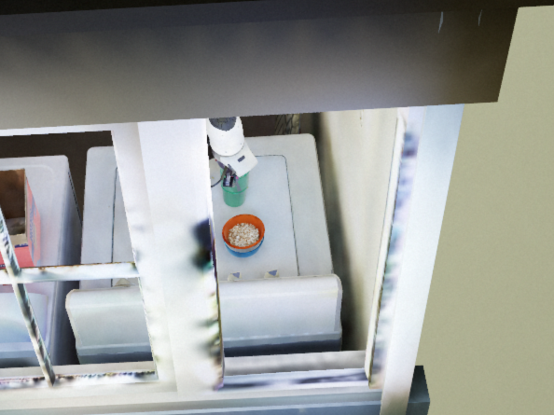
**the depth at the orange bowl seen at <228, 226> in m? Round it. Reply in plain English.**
Looks like 2.7 meters.

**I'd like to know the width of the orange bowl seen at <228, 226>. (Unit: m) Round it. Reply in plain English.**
Something like 0.1 meters.

